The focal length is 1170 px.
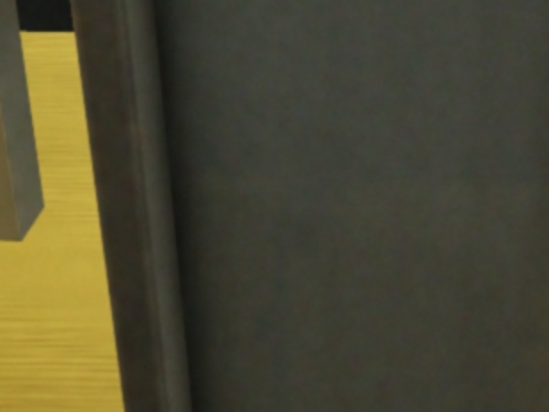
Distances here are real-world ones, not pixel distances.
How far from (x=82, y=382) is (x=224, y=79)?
403 mm

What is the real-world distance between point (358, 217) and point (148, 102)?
13 mm

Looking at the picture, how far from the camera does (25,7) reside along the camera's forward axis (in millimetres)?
1088

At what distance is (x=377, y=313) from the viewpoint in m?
0.065

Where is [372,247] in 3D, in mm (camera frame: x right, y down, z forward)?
(5, 2, 63)

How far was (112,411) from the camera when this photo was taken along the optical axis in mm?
433

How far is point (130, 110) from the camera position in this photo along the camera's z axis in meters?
0.053

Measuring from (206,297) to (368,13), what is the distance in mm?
19

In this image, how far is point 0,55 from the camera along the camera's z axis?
254 mm

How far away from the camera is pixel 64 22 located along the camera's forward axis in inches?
43.06

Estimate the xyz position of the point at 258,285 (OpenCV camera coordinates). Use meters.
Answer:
(-0.001, 0.004, 0.064)

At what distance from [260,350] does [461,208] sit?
0.57 inches

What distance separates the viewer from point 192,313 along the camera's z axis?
66 millimetres

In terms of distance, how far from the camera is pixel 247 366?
67mm

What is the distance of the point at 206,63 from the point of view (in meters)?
0.058

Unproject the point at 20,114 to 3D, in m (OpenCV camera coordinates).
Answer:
(-0.056, -0.020, 0.267)
